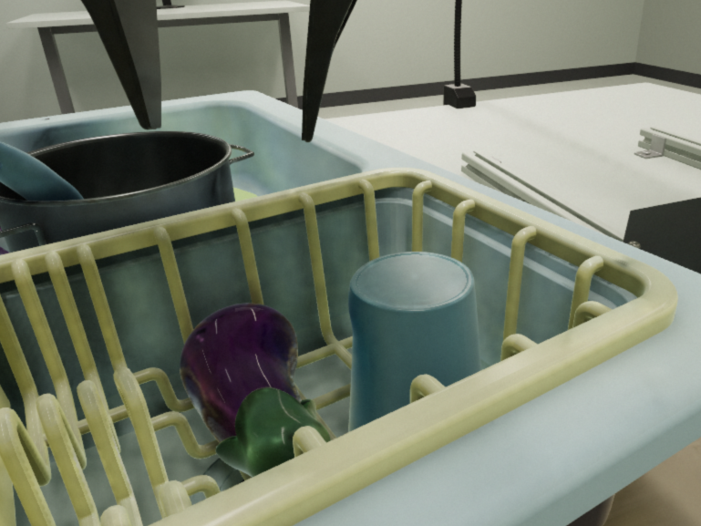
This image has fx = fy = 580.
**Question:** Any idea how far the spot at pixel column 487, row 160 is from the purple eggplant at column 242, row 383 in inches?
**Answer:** 16.8 inches

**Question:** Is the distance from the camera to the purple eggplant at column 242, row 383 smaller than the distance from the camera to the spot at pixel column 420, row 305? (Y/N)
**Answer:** N

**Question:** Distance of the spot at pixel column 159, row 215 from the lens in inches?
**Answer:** 8.7 inches

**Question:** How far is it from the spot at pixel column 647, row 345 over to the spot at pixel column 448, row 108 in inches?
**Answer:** 28.8 inches

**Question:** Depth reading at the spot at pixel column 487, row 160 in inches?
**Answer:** 21.3 inches

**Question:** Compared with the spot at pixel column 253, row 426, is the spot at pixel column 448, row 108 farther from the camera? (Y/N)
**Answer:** Y

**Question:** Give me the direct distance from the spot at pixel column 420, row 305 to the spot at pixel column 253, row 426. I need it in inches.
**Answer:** 2.1 inches

